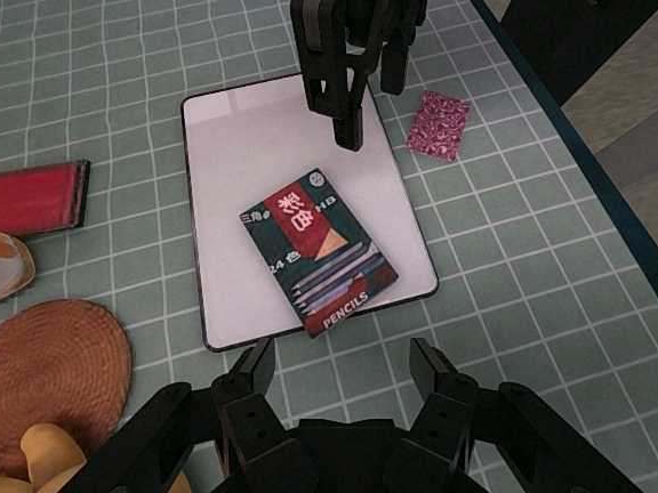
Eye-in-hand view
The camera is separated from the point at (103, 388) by twenty-three centimetres.
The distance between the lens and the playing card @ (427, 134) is twenty-nine centimetres.
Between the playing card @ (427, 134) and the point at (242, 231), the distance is twenty-three centimetres.
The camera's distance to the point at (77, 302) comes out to twenty-five centimetres.
